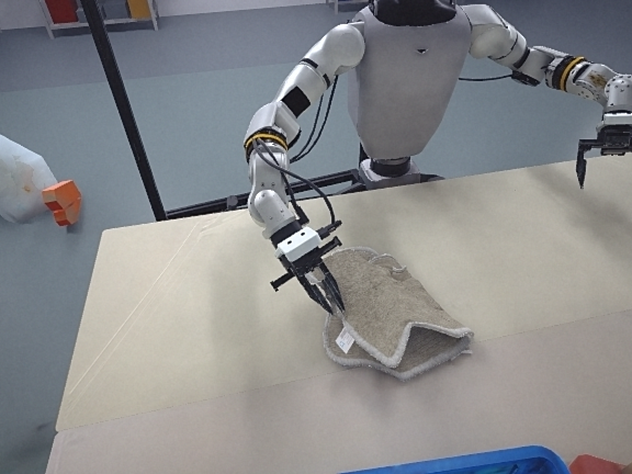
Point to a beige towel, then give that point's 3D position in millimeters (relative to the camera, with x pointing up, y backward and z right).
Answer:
(417,339), at (-150, -628, 148)

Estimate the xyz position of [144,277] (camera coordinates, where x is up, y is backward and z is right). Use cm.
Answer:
(-7.0, -74.3, -29.9)

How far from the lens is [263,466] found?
1.668 feet

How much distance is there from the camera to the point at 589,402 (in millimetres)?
562

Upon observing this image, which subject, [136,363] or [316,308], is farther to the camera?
[316,308]

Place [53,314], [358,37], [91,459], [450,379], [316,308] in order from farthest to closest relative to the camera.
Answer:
[53,314], [358,37], [316,308], [450,379], [91,459]

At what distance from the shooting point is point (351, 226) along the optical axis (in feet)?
2.737

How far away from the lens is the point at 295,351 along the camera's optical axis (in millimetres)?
627

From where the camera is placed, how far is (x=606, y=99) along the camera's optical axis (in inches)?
31.42

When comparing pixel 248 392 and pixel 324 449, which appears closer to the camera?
pixel 324 449

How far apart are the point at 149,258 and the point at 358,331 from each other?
1.375 feet

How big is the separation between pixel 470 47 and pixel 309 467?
29.78 inches

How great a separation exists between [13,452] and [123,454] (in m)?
1.074

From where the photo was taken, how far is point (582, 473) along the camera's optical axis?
0.464 meters

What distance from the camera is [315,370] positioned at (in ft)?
1.980

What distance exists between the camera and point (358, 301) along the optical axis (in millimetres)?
610

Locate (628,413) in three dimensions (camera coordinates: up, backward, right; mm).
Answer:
(-225, -550, 398)

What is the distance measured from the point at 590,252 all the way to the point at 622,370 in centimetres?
24.2
